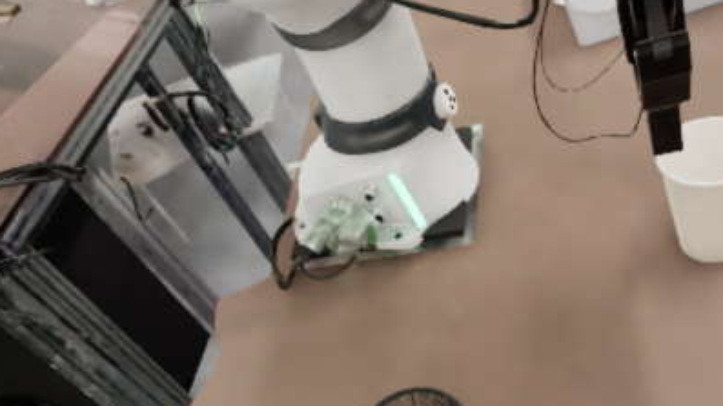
depth of pixel (252, 394): 666 mm.
depth of pixel (631, 91): 776 mm.
depth of pixel (547, 53): 895 mm.
depth of pixel (692, 212): 535 mm.
